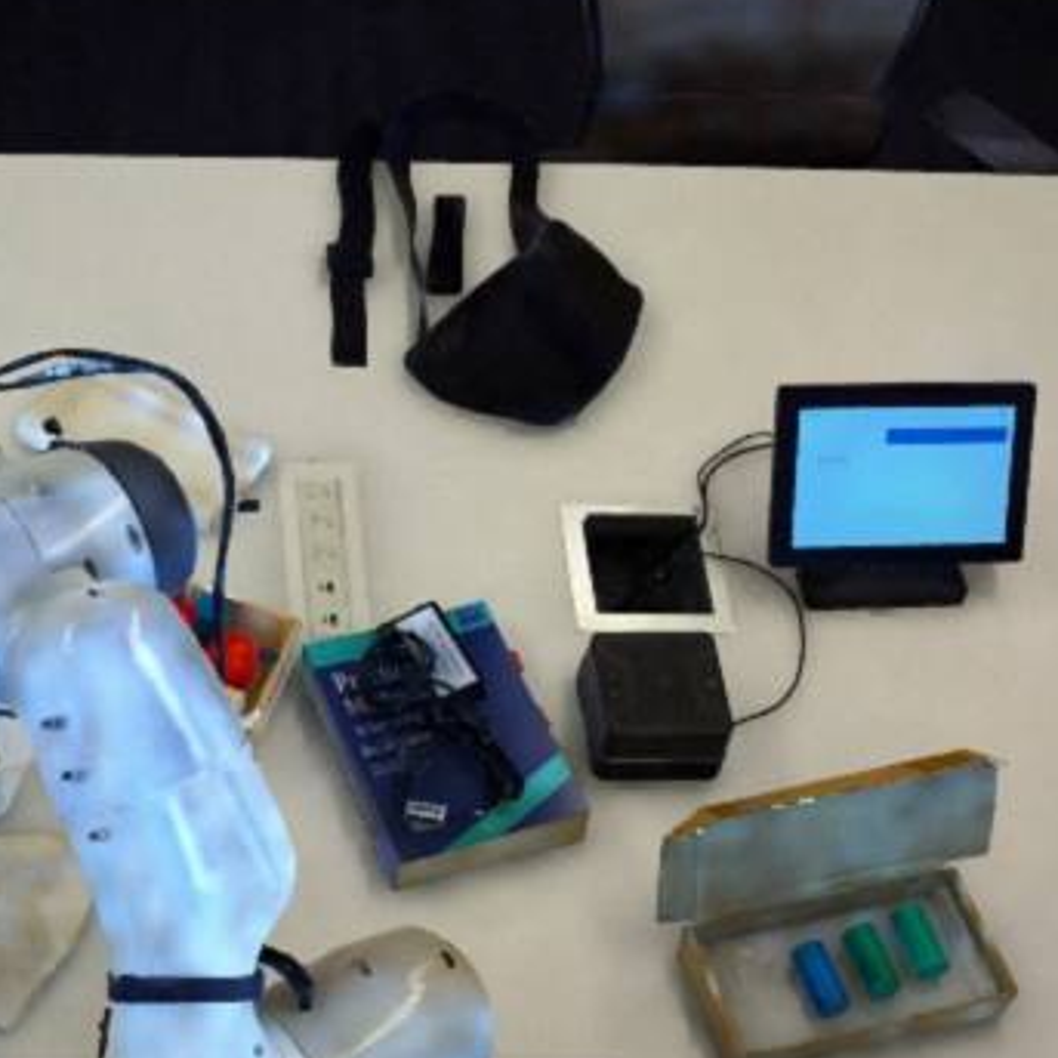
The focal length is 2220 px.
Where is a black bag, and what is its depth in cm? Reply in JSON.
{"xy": [525, 309], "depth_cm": 230.2}
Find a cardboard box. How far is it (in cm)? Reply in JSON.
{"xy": [760, 1025], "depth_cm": 187.1}
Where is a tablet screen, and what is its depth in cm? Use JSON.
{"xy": [951, 476], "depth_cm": 214.8}
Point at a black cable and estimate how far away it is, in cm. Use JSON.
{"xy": [451, 683], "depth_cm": 196.4}
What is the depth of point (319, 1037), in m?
1.19
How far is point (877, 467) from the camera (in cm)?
213.4
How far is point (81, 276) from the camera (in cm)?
235.6
